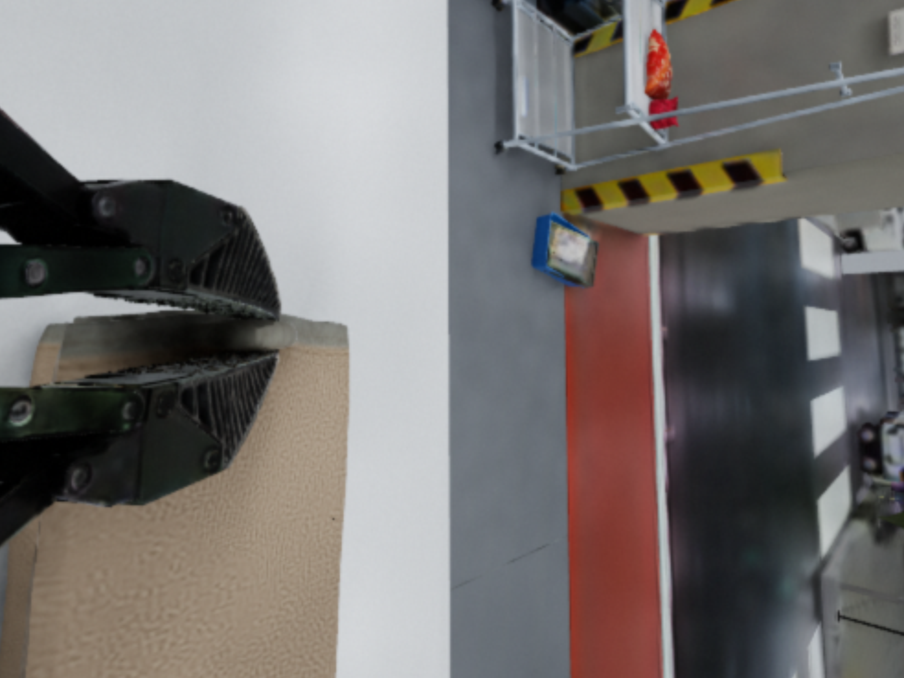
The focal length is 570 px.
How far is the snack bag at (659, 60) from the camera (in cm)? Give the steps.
Physical span ≈ 21.1 cm
Edges: (657, 99), (661, 34)
Span in the image = √((661 − 657)² + (99 − 34)²) = 65 px
Distance from the camera = focal length × physical span / span in the image = 570 × 21.1 / 65 = 185.0 cm
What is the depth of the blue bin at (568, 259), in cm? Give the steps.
Physical span ≈ 23.2 cm
Edges: (561, 282), (569, 222)
Span in the image = √((569 − 561)² + (282 − 222)²) = 61 px
Distance from the camera = focal length × physical span / span in the image = 570 × 23.2 / 61 = 216.8 cm
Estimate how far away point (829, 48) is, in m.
1.71
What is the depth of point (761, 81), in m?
1.83
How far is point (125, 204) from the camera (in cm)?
11.5
